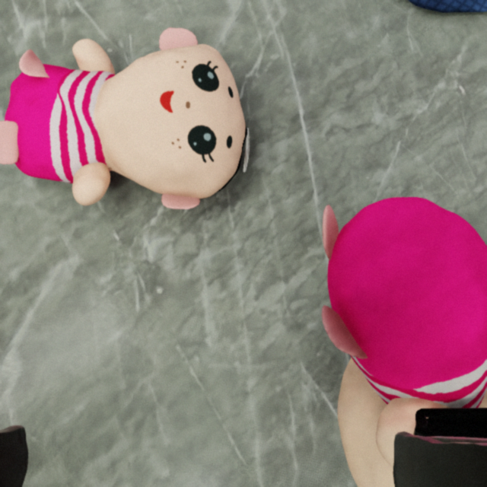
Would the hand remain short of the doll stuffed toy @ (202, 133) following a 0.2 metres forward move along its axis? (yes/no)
Yes.
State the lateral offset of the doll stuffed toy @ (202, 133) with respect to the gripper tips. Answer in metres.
Left: 0.020 metres.
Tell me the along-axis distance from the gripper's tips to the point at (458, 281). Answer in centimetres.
7.6 centimetres.
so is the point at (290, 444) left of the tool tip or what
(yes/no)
No.
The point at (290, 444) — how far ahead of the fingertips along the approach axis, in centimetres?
23.0 centimetres.
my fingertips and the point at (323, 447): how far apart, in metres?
0.336 metres.
